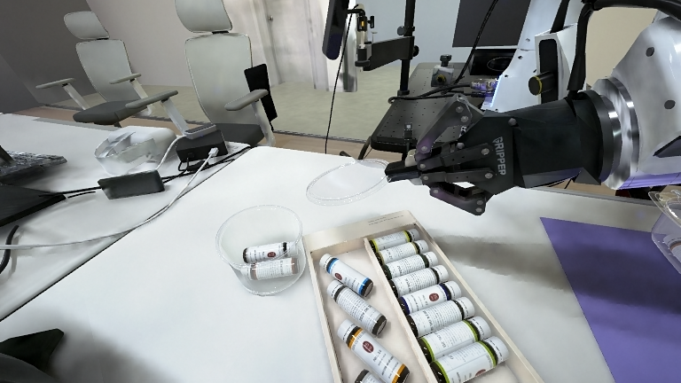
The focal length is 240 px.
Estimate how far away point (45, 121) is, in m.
1.105
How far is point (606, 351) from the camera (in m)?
0.255
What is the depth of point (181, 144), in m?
0.681
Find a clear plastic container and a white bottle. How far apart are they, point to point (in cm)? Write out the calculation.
Clear plastic container: at (259, 230), depth ≈ 38.8 cm
White bottle: at (458, 339), depth ≈ 25.3 cm
Difference across the image ≈ 26.7 cm
Depth difference = 38.8 − 25.3 = 13.5 cm
Total distance = √(difference across the image² + depth difference²) = √(26.7² + 13.5²) = 29.9 cm
